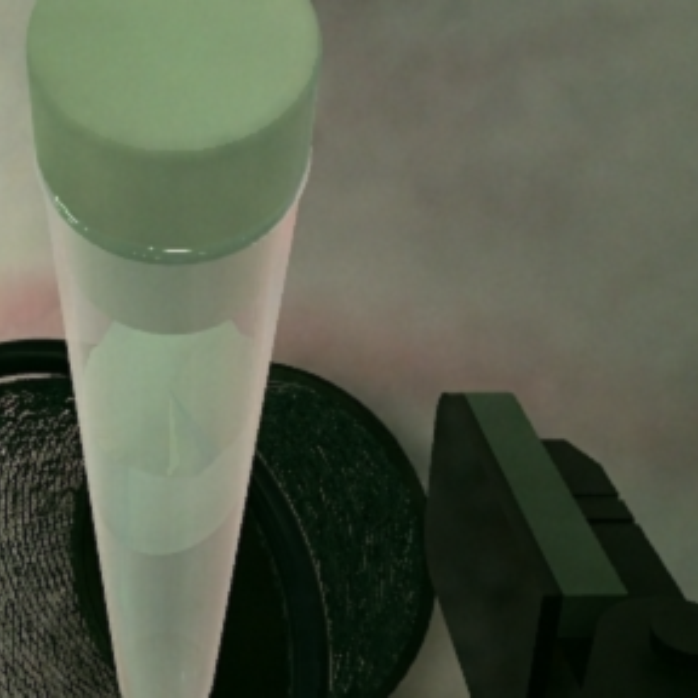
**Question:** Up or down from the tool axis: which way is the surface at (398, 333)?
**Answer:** down

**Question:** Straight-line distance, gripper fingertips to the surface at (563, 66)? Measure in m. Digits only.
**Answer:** 0.16

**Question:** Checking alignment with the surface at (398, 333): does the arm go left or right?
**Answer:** right

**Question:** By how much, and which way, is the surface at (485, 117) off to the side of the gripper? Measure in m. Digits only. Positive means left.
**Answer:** -0.07

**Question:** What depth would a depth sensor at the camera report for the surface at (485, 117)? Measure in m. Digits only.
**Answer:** 0.25

